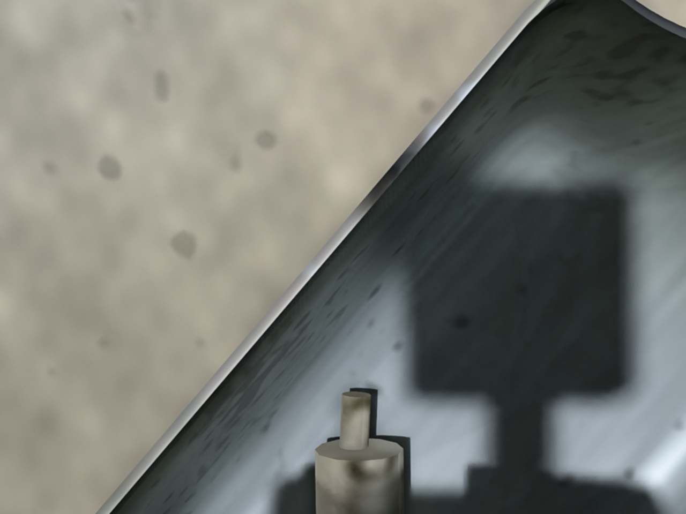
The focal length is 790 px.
The distance from the small cylinder located at [351, 467] to the spot at pixel [381, 400] is 22 mm.
The distance from the spot at pixel [685, 111] to the spot at pixel [317, 356] is 81 mm.
The distance from the spot at pixel [638, 47] to the spot at pixel [270, 377] is 81 mm.
